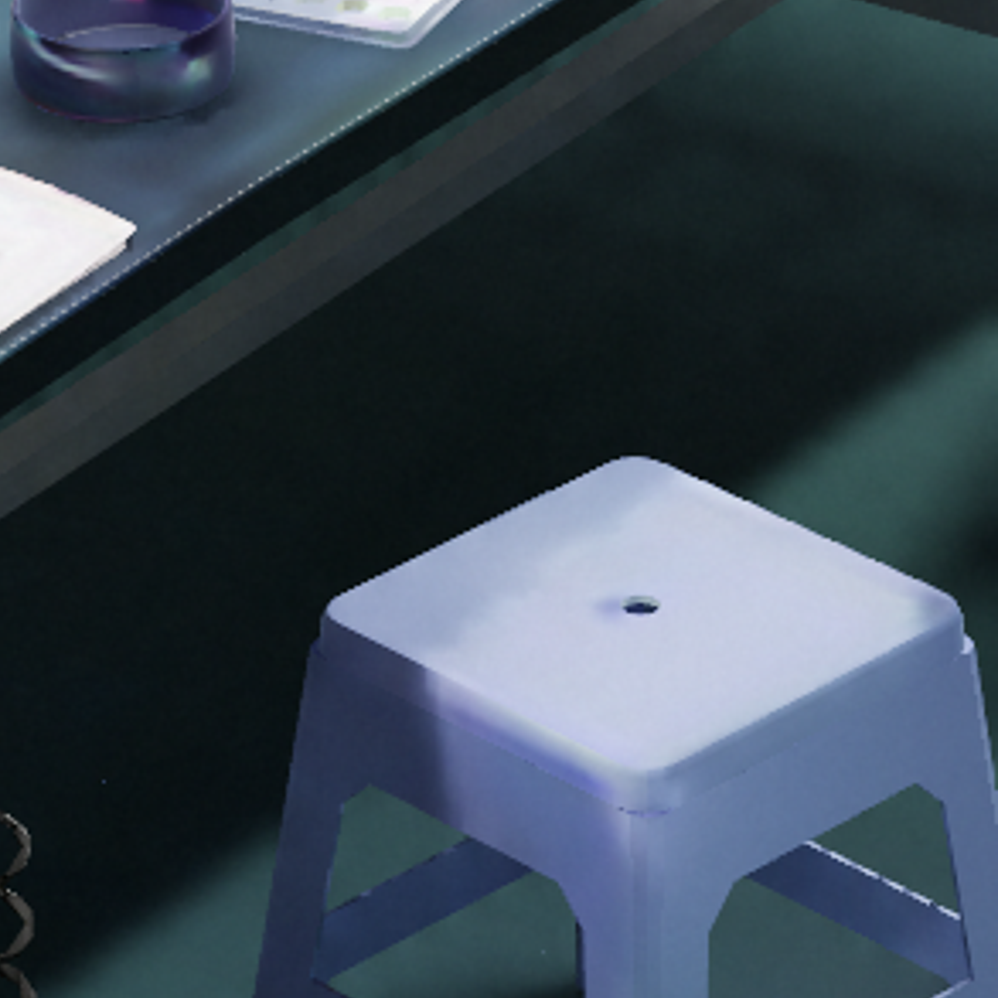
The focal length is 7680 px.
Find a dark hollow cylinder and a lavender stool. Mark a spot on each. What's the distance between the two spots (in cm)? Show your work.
Dark hollow cylinder: pixel (151, 52), depth: about 479.4 cm
Lavender stool: pixel (703, 659), depth: about 483.3 cm
Gap across the image: about 51.6 cm
Depth gap = 483.3 - 479.4 = 3.9 cm
Straight-line distance = sqrt(gap across the image^2 + depth gap^2) = sqrt(51.6^2 + 3.9^2) = 51.7 cm
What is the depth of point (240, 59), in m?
4.89
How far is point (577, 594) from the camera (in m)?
4.91
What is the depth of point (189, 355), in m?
5.79
